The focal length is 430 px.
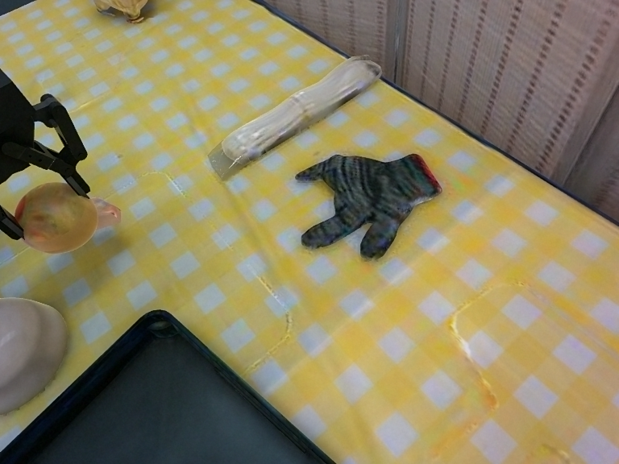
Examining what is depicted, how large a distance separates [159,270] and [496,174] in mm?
401

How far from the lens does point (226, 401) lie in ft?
1.289

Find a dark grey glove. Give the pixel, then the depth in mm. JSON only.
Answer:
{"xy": [384, 201], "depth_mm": 482}

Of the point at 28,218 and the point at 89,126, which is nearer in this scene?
the point at 28,218

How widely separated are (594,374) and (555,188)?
0.678 ft

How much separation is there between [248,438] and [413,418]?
0.143m

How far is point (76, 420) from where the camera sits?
1.307ft

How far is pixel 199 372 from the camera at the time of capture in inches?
16.16

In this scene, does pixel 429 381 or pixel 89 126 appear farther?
pixel 89 126

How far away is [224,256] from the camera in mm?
484

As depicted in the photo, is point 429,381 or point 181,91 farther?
point 181,91

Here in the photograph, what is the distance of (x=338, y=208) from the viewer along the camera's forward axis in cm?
49.2

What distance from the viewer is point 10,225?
1.308 ft

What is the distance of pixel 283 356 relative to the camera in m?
0.414

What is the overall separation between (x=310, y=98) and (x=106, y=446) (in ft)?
1.483

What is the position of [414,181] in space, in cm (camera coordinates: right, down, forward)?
(12.0, -5.8, 49.5)

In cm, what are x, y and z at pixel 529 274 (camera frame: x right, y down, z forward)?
(21.9, 4.2, 43.1)

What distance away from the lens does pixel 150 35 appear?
2.474ft
